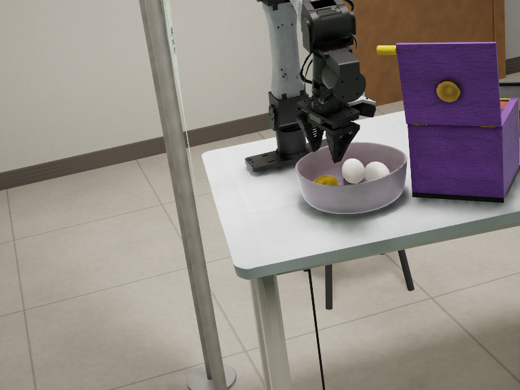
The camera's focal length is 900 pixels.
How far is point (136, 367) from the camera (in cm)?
260.9
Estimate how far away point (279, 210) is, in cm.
170.0
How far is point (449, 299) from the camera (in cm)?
273.2
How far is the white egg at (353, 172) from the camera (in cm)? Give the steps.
Actual size: about 5.0 cm
Endpoints: (353, 158), (353, 183)
Apparent size = 183 - 158 = 25 px
Distance = focal length * actual size / apparent size = 900 * 5.0 / 25 = 180.0 cm
